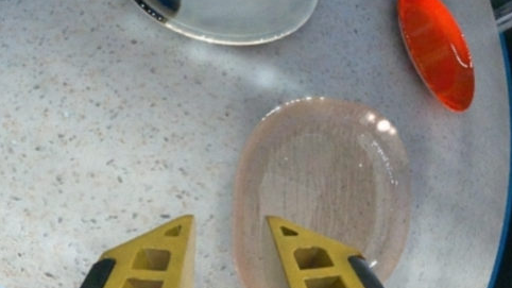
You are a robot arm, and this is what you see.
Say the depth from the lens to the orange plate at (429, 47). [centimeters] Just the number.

22.5

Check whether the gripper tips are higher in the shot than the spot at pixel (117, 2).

no

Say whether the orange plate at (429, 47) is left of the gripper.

no

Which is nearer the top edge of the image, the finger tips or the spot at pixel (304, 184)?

the spot at pixel (304, 184)

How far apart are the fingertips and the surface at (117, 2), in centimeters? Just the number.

15.8

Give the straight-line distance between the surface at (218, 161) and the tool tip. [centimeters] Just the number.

6.5

